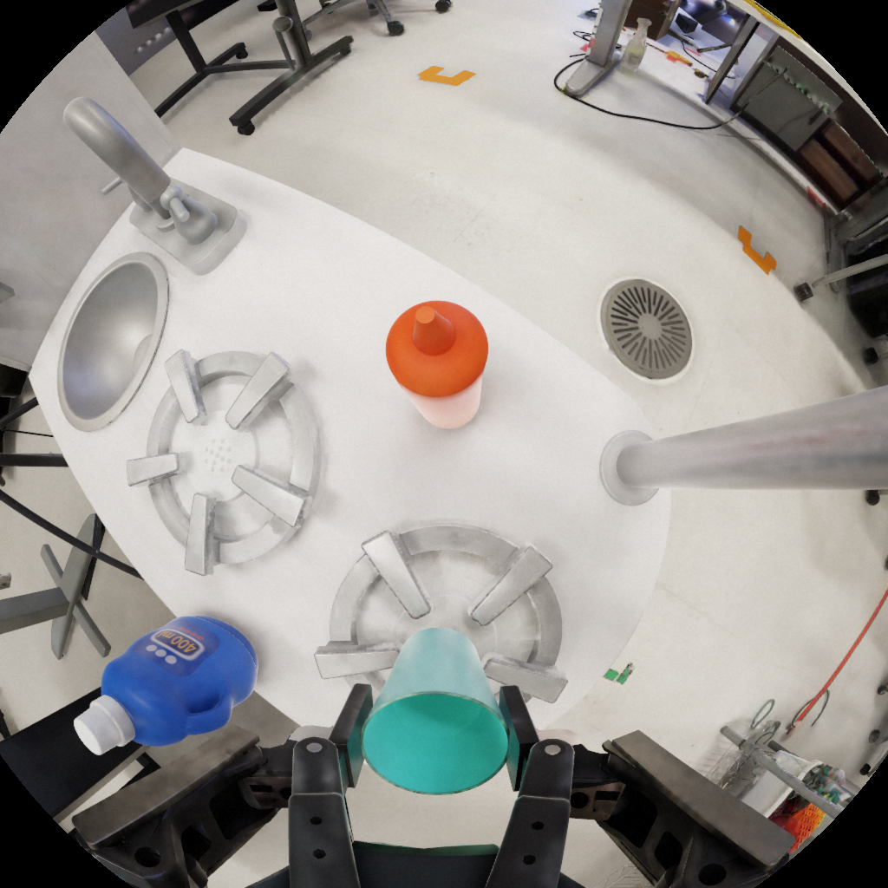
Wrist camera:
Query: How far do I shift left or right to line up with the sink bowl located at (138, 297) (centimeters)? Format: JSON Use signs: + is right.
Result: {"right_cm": -29.8}
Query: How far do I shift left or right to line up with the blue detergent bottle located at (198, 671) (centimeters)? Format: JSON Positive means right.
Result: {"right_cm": -12.6}
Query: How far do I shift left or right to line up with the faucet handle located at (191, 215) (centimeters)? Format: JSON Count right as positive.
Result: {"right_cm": -17.1}
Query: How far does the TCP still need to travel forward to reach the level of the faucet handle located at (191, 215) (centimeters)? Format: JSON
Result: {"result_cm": 4.2}
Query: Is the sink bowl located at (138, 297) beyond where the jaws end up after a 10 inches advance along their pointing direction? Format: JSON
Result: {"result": false}
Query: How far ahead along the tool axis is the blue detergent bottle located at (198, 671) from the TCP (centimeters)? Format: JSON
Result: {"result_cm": 2.6}
